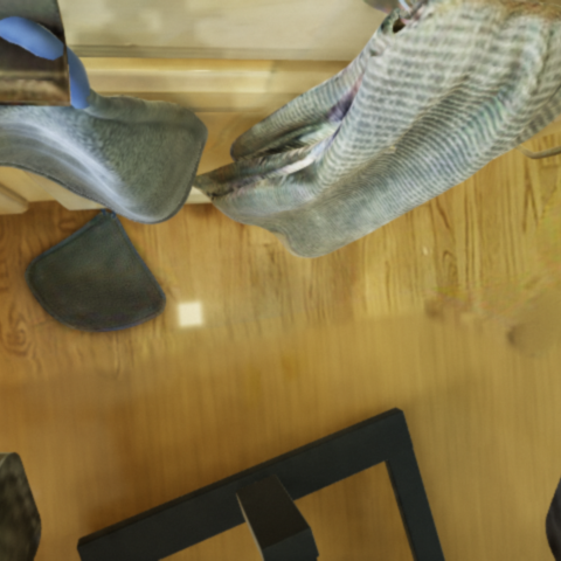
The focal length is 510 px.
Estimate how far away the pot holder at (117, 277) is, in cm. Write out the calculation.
Real size: about 18.6 cm
Edge pixels: (48, 313), (140, 256)
Size in the image = sqrt((140 - 48)^2 + (313 - 256)^2) = 108 px
Distance = focal length * real size / size in the image = 510 * 18.6 / 108 = 87.8 cm
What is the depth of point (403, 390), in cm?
108.7
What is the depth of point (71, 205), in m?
0.71
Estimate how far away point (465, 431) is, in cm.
113.0
